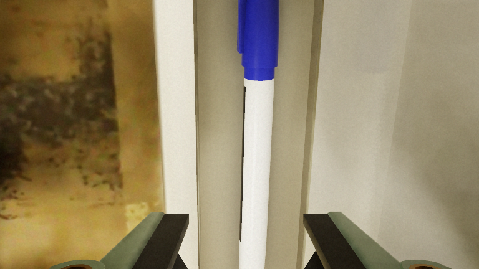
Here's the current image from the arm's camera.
> How far does the blue-capped marker sit from the gripper fingertips? In metres, please.
0.068
> How far does the spot at pixel (313, 75) sit from the gripper fingertips? In metres, please.
0.082
> How far does the spot at pixel (309, 179) sit from the gripper fingertips? In metres, please.
0.071
> How far does the spot at pixel (265, 169) sit from the gripper fingertips? In metres, please.
0.054
